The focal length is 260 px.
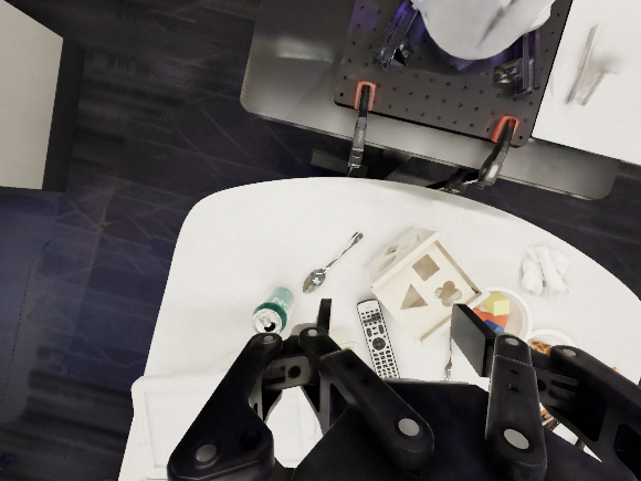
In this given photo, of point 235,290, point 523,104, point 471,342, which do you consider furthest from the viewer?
point 235,290

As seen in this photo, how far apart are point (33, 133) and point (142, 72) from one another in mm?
540

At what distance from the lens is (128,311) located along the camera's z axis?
4.731 feet

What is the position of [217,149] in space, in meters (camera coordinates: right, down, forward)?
(-0.519, -0.461, 1.307)

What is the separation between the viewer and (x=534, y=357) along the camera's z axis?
0.106 metres

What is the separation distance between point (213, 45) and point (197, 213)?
1140mm

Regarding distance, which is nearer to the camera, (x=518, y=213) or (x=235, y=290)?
(x=235, y=290)

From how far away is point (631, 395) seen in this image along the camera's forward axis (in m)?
0.079

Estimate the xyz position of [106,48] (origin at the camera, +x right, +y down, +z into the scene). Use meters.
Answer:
(-1.053, -0.953, 1.285)

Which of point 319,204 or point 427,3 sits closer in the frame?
point 427,3

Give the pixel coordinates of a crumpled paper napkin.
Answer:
(552, 272)

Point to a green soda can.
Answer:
(281, 300)

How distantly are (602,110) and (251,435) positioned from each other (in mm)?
587

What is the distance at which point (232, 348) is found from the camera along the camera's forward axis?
2.014ft

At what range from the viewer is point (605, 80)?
1.178 ft

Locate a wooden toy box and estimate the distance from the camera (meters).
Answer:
[426, 315], 0.440 meters

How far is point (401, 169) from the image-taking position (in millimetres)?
1257

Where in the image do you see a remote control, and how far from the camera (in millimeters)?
[381, 369], 571 millimeters

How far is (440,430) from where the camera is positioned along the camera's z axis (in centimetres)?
7.1

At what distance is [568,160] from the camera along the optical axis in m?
0.382

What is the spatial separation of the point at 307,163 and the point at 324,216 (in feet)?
2.623

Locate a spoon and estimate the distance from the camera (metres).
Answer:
[307,286], 0.568 metres
